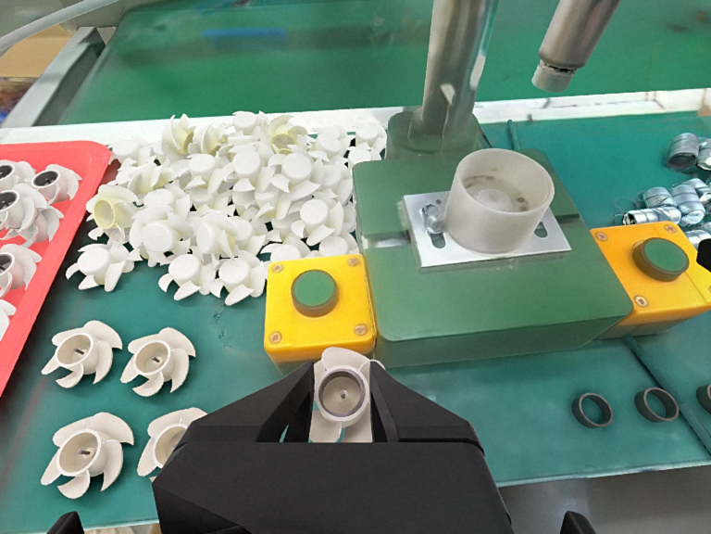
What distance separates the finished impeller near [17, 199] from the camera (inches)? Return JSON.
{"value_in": 11.1}

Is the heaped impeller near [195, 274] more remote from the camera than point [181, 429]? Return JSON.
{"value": true}

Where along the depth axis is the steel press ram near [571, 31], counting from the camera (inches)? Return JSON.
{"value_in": 5.1}

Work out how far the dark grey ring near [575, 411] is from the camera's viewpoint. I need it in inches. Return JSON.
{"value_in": 9.2}

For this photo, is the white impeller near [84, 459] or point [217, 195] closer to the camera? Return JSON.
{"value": "white impeller near [84, 459]"}

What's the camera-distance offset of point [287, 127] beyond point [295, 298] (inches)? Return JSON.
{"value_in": 4.6}

